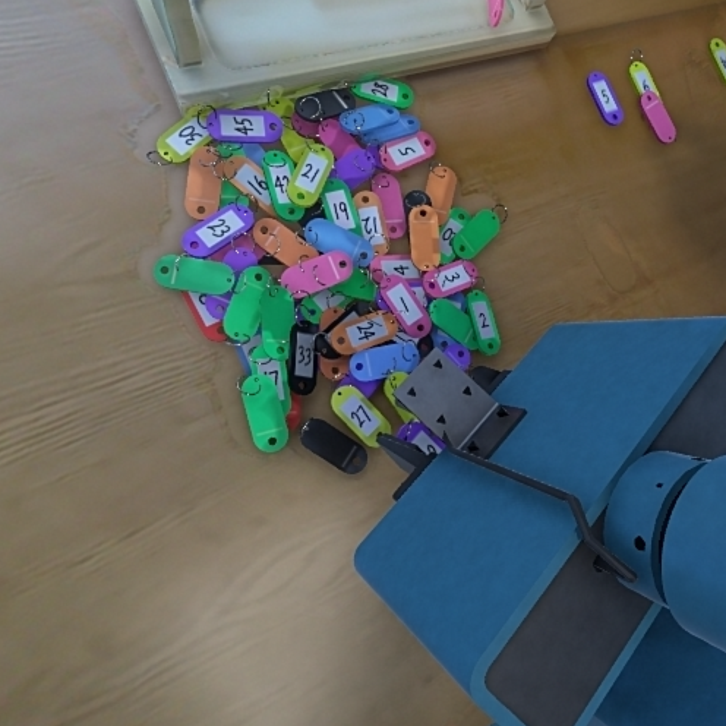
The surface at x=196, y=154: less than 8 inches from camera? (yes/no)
No.
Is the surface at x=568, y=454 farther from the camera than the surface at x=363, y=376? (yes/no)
No.
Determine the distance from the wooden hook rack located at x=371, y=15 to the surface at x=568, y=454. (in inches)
Roughly 14.6 inches.
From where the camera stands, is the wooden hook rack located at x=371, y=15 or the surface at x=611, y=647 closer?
The surface at x=611, y=647.
